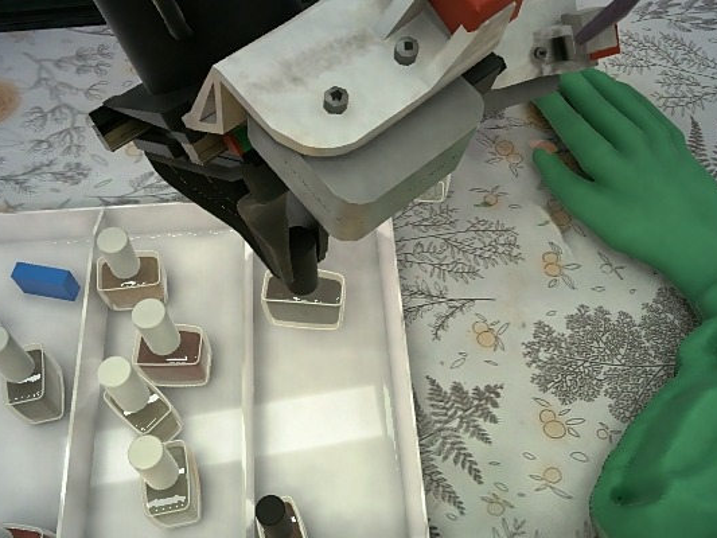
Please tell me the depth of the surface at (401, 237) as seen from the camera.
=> around 44.5 cm
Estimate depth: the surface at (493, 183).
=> around 46.5 cm
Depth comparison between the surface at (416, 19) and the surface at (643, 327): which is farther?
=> the surface at (643, 327)
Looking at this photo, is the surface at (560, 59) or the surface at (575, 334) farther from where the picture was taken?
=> the surface at (575, 334)
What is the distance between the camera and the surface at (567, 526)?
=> around 36.3 cm
